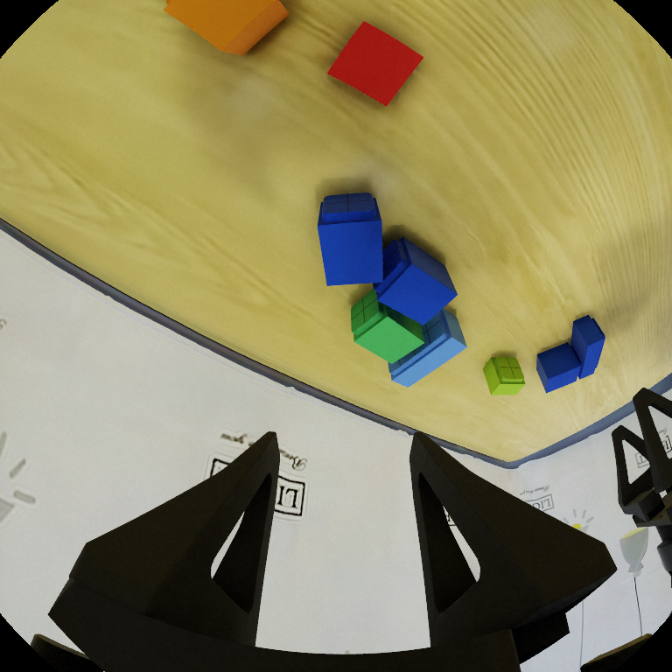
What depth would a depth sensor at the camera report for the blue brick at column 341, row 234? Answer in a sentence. The blue brick at column 341, row 234 appears at a camera distance of 144 mm.
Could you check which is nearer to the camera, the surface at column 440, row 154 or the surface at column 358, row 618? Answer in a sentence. When the surface at column 440, row 154 and the surface at column 358, row 618 are compared by distance to the camera, the closer is the surface at column 440, row 154.
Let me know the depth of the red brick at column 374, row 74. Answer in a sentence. The depth of the red brick at column 374, row 74 is 97 mm.
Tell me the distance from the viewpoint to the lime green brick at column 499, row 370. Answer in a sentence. The camera sees the lime green brick at column 499, row 370 at a depth of 251 mm.
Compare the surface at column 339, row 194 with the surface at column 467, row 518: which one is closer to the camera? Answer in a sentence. The surface at column 339, row 194 and the surface at column 467, row 518 differ in depth, and the closer of them is the surface at column 467, row 518.
